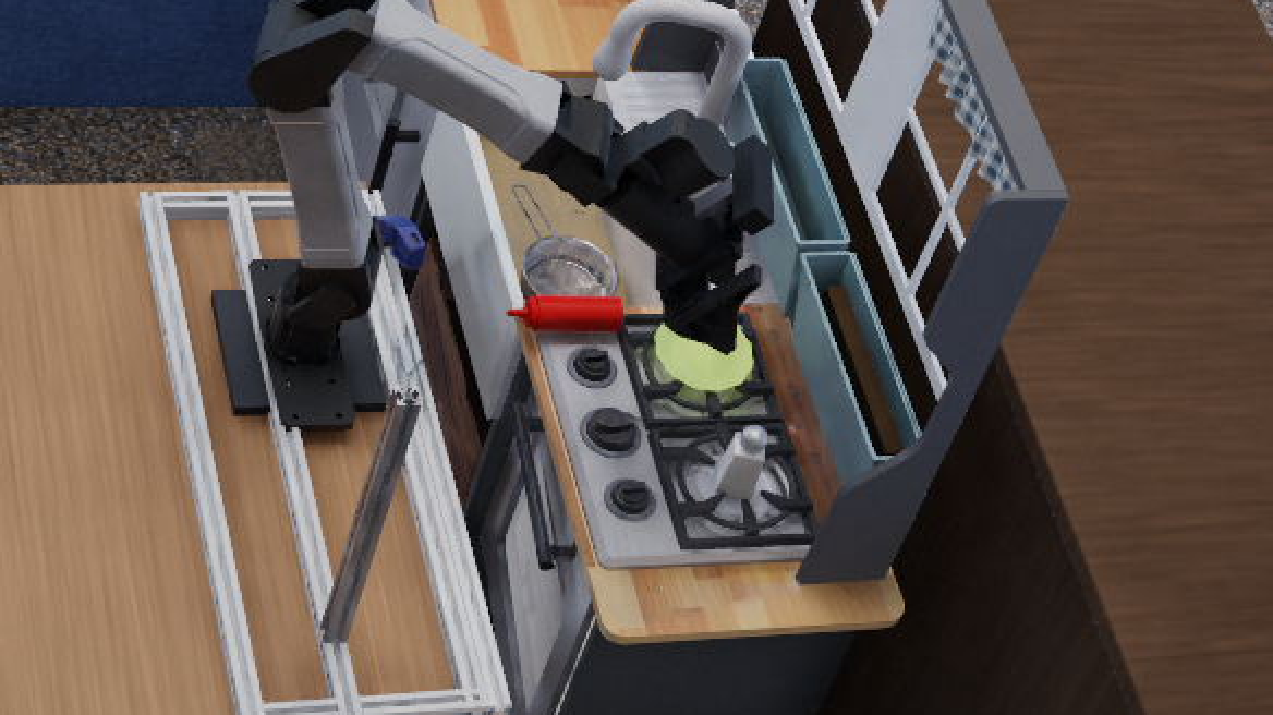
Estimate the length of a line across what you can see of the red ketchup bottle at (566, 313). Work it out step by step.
Real span ≈ 11.0 cm
Edges: (507, 311), (623, 315)
Span in the image = sqrt((623 - 507)^2 + (315 - 311)^2) = 116 px
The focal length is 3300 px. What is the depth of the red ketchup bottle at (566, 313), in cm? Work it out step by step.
Distance = focal length * real span / span in the image = 3300 * 11.0 / 116 = 312.9 cm
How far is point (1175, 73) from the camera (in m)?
3.474
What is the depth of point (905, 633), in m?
3.355
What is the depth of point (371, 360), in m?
3.056
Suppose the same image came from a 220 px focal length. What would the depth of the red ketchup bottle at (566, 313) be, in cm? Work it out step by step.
Distance = focal length * real span / span in the image = 220 * 11.0 / 116 = 20.9 cm
